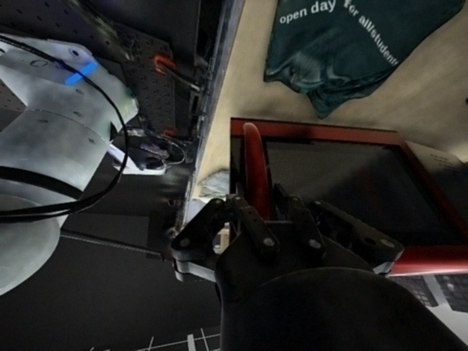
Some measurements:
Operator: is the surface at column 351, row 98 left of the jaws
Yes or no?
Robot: No
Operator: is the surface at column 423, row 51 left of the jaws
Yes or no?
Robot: No
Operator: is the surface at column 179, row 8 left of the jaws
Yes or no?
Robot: Yes
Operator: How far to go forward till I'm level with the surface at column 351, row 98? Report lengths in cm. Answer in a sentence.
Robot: Along where the gripper points, the separation between its tips and the surface at column 351, row 98 is 10.5 cm.
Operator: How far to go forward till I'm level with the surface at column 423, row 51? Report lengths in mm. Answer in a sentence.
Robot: The forward offset of the surface at column 423, row 51 from the gripper's fingertips along the tool axis is 94 mm.
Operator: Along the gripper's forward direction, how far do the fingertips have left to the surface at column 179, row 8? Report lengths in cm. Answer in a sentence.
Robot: The forward distance from the fingertips along the gripper's axis to the surface at column 179, row 8 is 17.5 cm.
